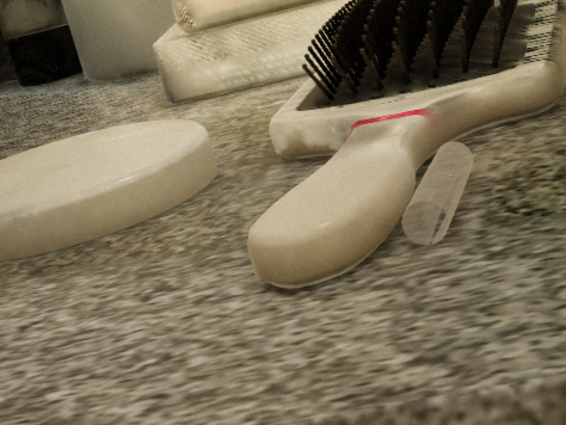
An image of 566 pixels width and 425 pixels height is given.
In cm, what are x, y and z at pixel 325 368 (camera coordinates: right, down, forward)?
(0.8, 2.8, 25.4)

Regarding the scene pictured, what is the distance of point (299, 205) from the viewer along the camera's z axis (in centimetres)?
31.2

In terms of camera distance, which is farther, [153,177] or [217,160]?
[217,160]

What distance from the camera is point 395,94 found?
0.398 m

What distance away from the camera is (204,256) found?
1.119 feet

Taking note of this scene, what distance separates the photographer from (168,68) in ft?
1.774

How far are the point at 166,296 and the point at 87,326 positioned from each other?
19mm

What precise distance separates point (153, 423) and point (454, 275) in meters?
0.070

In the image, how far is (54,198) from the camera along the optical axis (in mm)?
379

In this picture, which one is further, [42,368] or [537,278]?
[42,368]

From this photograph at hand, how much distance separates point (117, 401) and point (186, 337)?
28mm

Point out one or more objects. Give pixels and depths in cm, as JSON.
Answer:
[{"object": "white hairbrush", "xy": [416, 57], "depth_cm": 41.3}, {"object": "white round lid", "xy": [17, 225], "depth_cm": 37.9}, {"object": "clear plastic sleeve", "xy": [447, 182], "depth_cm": 31.7}]

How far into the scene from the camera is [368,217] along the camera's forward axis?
0.304m

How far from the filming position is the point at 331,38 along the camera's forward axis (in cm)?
43.6

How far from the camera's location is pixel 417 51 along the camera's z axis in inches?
16.48

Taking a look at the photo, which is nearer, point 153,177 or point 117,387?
point 117,387

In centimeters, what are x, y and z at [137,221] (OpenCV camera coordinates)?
(-3.9, 0.2, 38.5)

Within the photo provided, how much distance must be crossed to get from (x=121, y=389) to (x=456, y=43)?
7.44 inches
